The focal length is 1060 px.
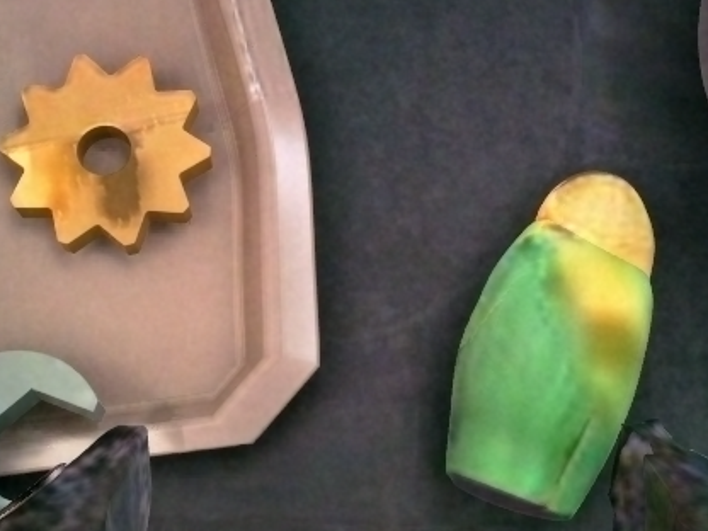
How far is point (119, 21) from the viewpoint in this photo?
0.936 feet

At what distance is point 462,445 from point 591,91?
0.361 feet

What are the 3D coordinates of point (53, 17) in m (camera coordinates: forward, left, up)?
(0.284, 0.081, 0.066)

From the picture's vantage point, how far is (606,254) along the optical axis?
246 millimetres

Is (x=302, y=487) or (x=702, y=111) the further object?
(x=702, y=111)

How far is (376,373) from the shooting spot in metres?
0.268

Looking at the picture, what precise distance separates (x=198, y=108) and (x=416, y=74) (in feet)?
0.197

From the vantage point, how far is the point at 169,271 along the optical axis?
0.268m

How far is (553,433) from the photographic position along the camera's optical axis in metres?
0.232

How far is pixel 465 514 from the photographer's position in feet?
0.852

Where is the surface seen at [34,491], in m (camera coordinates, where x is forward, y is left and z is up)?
(0.107, 0.033, -0.023)

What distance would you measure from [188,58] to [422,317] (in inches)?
3.67

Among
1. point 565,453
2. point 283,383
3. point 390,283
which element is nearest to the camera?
point 565,453

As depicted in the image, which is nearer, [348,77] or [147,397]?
[147,397]

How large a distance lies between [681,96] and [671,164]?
20 mm

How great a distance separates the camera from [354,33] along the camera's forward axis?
293 mm

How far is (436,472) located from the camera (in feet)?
0.860
